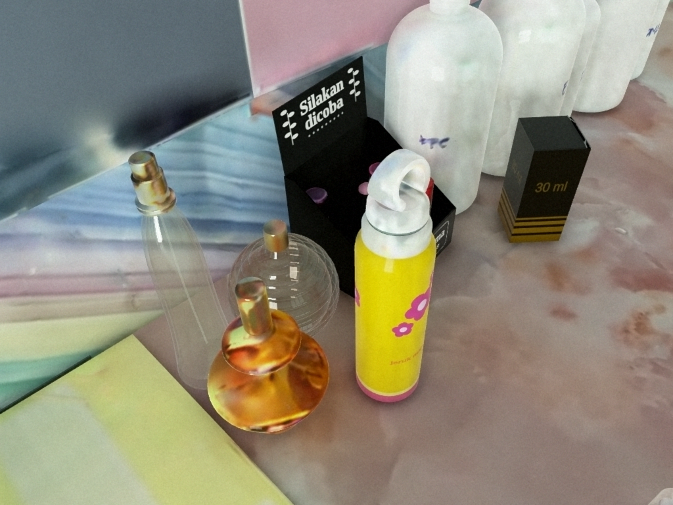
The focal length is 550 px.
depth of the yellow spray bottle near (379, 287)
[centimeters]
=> 31.4 cm
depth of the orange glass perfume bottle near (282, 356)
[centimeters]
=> 32.9 cm
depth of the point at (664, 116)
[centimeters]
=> 65.6 cm
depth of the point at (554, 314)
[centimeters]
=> 45.4 cm
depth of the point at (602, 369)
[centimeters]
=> 41.7 cm
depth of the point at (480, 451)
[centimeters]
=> 37.5 cm
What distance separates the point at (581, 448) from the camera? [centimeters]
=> 37.4 cm
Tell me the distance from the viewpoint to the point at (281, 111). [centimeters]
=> 40.4 cm
